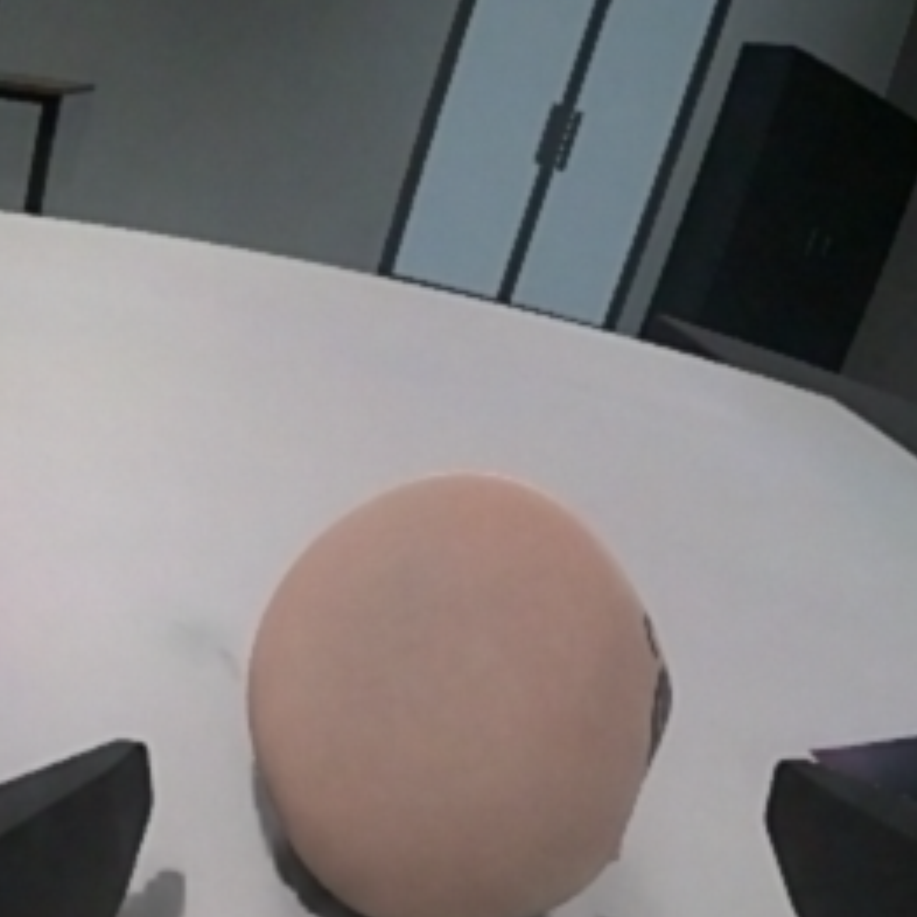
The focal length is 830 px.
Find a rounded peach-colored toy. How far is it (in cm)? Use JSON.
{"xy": [470, 635], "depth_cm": 12.2}
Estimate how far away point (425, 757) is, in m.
0.115
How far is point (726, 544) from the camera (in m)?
0.380
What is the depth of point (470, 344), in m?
0.561
